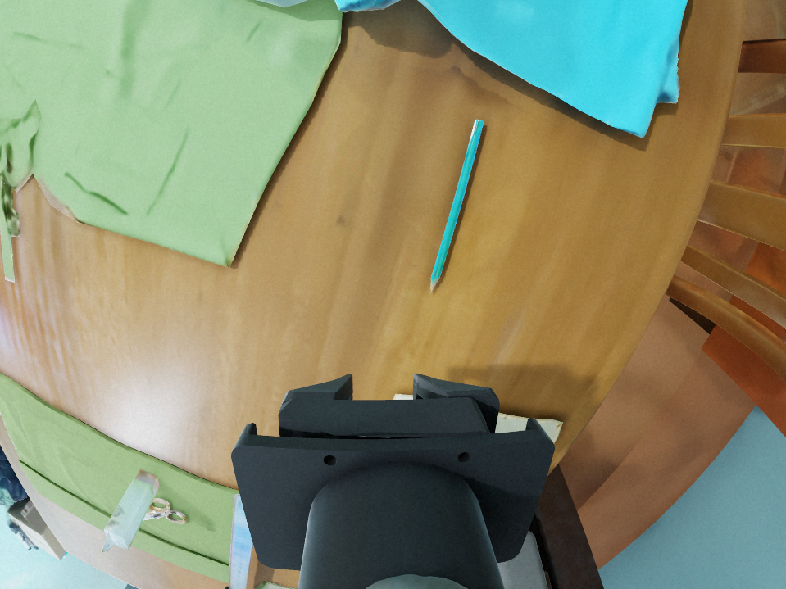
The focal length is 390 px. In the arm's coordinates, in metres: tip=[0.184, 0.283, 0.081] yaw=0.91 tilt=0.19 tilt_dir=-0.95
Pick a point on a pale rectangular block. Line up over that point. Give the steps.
Pale rectangular block: at (138, 507)
Spot straight below the gripper: (385, 303)
Gap right in the picture ~ -0.292 m
Gap up in the picture ~ -0.265 m
Picture right, in the arm's axes = (cos(yaw), sin(yaw)) = (cos(0.91), sin(0.91)) = (0.614, 0.790)
Picture up, in the arm's axes = (-sin(yaw), cos(yaw)) = (-0.790, 0.614)
Move = gap right * picture right + gap up * picture up = -0.292 * (0.614, 0.790) + (-0.265) * (-0.790, 0.614) = (0.030, -0.393) m
New position = tip + move = (0.184, 0.283) + (0.030, -0.393) = (0.214, -0.110) m
Length of the move = sqrt(0.030**2 + (-0.393)**2) = 0.394 m
Lined up to begin with (within 0.02 m)? 0.394 >= 0.02, so no
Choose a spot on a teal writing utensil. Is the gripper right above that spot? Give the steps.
Teal writing utensil: at (469, 161)
Spot straight below the gripper: (385, 303)
Gap right in the picture ~ 0.056 m
Gap up in the picture ~ 0.112 m
Picture right, in the arm's axes = (cos(yaw), sin(yaw)) = (cos(0.91), sin(0.91)) = (0.614, 0.790)
Picture up, in the arm's axes = (-sin(yaw), cos(yaw)) = (-0.790, 0.614)
Move = gap right * picture right + gap up * picture up = 0.056 * (0.614, 0.790) + 0.112 * (-0.790, 0.614) = (-0.054, 0.113) m
New position = tip + move = (0.184, 0.283) + (-0.054, 0.113) = (0.130, 0.396) m
Length of the move = sqrt((-0.054)**2 + 0.113**2) = 0.125 m
Lined up (within 0.02 m)? 0.125 >= 0.02, so no
